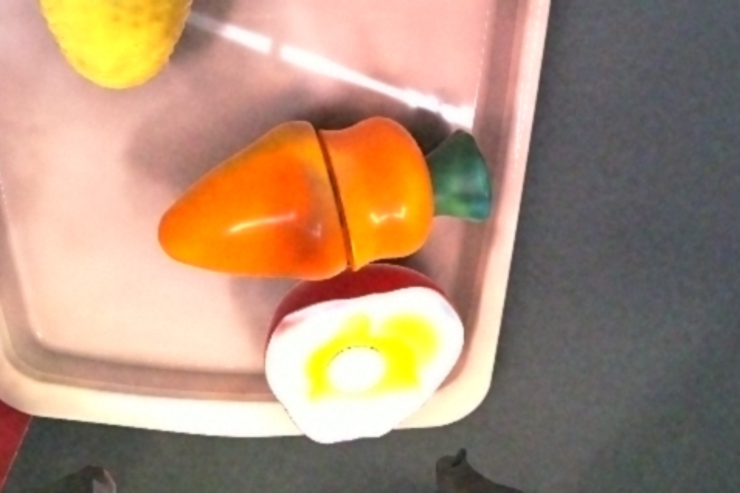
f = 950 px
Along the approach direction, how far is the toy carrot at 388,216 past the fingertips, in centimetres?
Around 4.4cm to go.

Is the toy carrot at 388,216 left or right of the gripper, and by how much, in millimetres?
24mm to the right to line up with the toy carrot at 388,216.

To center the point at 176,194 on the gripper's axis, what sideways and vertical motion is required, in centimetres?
To line the gripper up with the point at 176,194 in its own frame, it should move 3.0cm to the left and 4.6cm up.

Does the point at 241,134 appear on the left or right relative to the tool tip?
Left!

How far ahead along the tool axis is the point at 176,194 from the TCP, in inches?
About 3.2in along the axis.

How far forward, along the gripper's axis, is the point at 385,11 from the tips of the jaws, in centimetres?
Approximately 6.7cm.

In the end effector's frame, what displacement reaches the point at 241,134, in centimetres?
The TCP reaches the point at 241,134 after a tool-frame translation of 1.2cm to the left, 6.3cm up and 7.7cm forward.

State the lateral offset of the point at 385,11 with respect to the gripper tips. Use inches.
Roughly 1.0in to the right.

